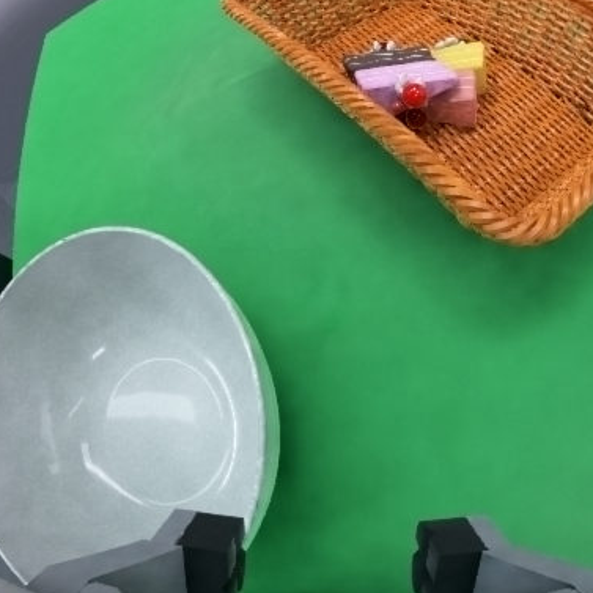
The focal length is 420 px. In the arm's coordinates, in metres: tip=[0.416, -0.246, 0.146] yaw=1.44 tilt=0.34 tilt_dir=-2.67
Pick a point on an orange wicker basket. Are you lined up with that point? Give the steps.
Orange wicker basket: pixel (491, 192)
Spot straight below the gripper: (374, 473)
Gap right in the picture ≈ 0.080 m
Gap up in the picture ≈ 0.173 m
Picture right, in the arm's axes = (cos(yaw), sin(yaw)) = (cos(1.44), sin(1.44)) = (0.130, 0.991)
Picture up, in the arm's axes = (-sin(yaw), cos(yaw)) = (-0.991, 0.130)
Move = gap right × picture right + gap up × picture up = 0.080 × (0.130, 0.991) + 0.173 × (-0.991, 0.130) = (-0.161, 0.102) m
Goal = tip + move = (0.416, -0.246) + (-0.161, 0.102) = (0.255, -0.144) m
Distance to move = √((-0.161)² + 0.102²) = 0.191 m
Lined up (within 0.02 m)? 0.191 ≥ 0.02, so no
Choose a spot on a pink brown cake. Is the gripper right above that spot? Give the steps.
Pink brown cake: pixel (383, 82)
Spot straight below the gripper: (374, 473)
Gap right in the picture ≈ 0.013 m
Gap up in the picture ≈ 0.230 m
Picture right, in the arm's axes = (cos(yaw), sin(yaw)) = (cos(1.44), sin(1.44)) = (0.130, 0.991)
Picture up, in the arm's axes = (-sin(yaw), cos(yaw)) = (-0.991, 0.130)
Move = gap right × picture right + gap up × picture up = 0.013 × (0.130, 0.991) + 0.230 × (-0.991, 0.130) = (-0.226, 0.043) m
Goal = tip + move = (0.416, -0.246) + (-0.226, 0.043) = (0.190, -0.203) m
Distance to move = √((-0.226)² + 0.043²) = 0.230 m
Lined up (within 0.02 m)? 0.230 ≥ 0.02, so no
